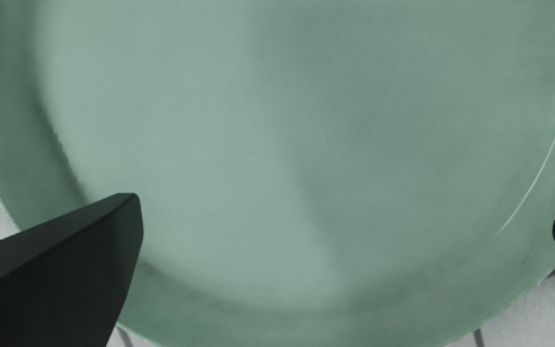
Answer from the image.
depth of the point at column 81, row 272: 68 millimeters
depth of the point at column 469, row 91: 134 millimeters
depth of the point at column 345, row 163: 139 millimeters
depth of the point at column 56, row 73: 133 millimeters
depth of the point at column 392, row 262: 147 millimeters
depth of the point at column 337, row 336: 145 millimeters
